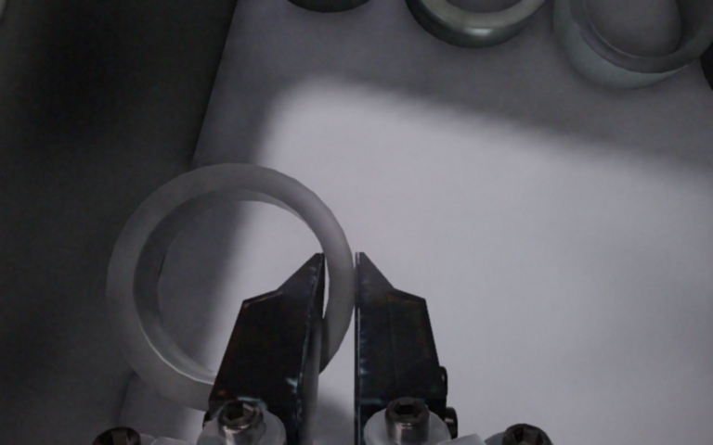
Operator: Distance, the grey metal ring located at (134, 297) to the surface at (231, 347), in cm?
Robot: 4.8 centimeters
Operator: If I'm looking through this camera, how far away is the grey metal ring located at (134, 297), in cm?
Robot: 12.6 centimeters
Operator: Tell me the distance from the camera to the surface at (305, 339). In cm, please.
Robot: 9.0 centimeters
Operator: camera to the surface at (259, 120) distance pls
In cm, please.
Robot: 21.3 centimeters
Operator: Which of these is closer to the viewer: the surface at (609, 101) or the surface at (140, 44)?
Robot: the surface at (140, 44)
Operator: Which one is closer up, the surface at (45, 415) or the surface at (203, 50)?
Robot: the surface at (45, 415)
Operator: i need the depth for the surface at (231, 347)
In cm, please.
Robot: 8.8 centimeters
